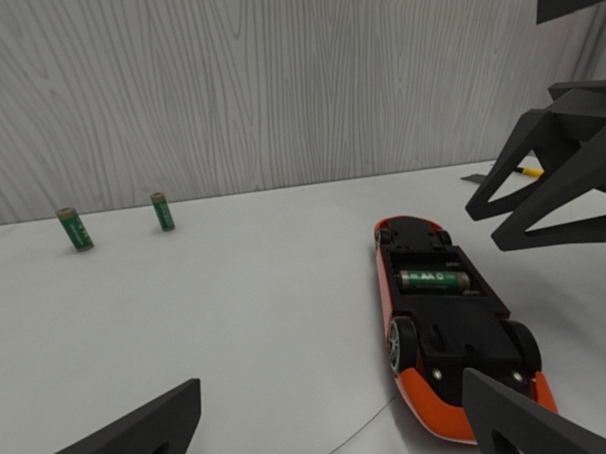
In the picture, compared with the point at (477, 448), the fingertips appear higher.
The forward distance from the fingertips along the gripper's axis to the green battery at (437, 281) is 9.0 centimeters.
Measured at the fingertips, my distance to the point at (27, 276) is 32.6 centimeters.
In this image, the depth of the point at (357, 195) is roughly 38.7 centimeters.
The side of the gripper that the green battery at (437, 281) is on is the right.
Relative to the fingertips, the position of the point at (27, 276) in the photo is higher.
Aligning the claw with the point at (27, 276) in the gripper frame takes 29.4 centimeters left and 1.6 centimeters down.
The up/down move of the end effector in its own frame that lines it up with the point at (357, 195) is 5.4 centimeters up.
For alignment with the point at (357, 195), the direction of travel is right.
